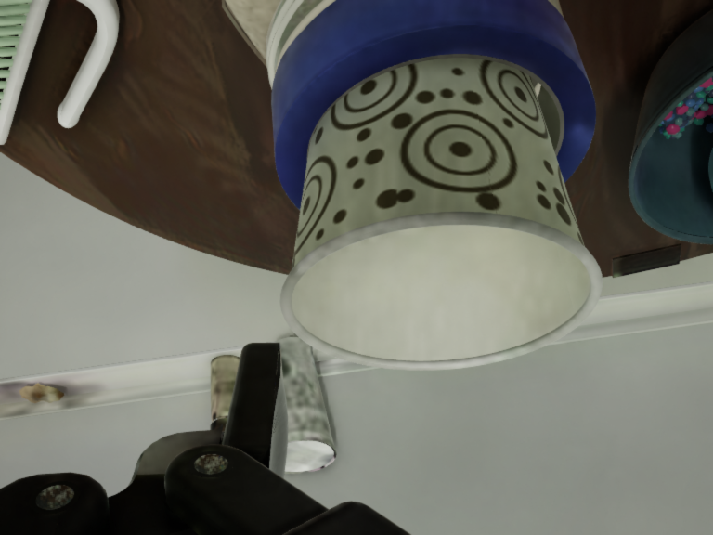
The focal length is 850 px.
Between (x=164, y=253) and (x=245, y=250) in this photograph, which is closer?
(x=245, y=250)

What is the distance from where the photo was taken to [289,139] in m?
0.25

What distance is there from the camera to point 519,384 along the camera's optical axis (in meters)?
1.10

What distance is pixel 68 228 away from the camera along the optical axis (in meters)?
1.25

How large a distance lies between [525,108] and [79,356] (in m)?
0.99

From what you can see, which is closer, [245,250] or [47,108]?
[47,108]

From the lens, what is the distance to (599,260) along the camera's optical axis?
0.64 meters

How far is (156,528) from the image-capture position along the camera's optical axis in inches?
4.16

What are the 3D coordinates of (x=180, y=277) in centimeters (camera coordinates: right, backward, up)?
(-24.3, -117.7, -1.3)

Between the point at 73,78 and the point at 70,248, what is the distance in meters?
0.82

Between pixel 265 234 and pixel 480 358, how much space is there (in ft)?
1.08

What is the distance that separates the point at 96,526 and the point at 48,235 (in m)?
1.22

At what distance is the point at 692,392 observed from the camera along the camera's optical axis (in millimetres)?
1071

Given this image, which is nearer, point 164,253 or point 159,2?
point 159,2

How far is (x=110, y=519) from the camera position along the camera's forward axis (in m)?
0.11

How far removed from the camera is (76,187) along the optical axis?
1.702 ft

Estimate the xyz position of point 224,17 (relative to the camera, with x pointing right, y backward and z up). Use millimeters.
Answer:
(-66, -426, 125)
